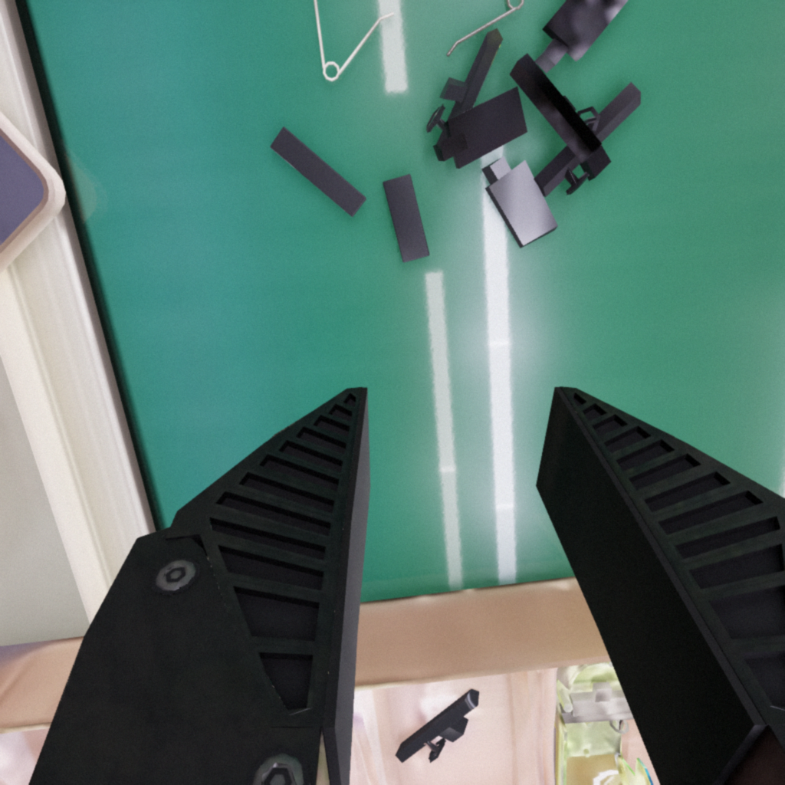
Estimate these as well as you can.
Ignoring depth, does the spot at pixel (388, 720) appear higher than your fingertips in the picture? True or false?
False.
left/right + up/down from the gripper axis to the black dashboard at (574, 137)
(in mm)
48 right, 57 up
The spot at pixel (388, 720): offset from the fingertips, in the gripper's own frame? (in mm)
17 left, 198 down, 38 forward
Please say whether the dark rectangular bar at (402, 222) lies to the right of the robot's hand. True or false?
False.
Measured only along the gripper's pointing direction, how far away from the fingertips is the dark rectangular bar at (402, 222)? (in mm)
105
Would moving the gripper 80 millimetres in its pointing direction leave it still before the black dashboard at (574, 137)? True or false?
True.
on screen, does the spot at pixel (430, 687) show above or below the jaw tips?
Below.
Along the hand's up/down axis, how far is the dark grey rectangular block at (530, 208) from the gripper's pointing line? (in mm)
33 up
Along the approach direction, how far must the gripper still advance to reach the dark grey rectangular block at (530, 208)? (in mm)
106
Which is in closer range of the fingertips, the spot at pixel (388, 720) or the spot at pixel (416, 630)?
spot at pixel (416, 630)
